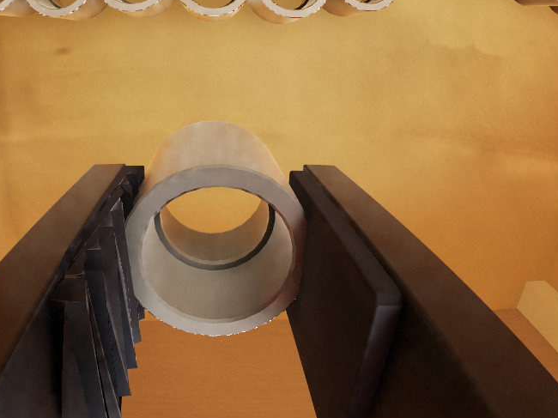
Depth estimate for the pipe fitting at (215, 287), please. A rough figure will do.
0.08m
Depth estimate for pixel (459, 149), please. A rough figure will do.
0.23m
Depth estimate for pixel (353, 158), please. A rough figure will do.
0.22m
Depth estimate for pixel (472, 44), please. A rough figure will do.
0.21m
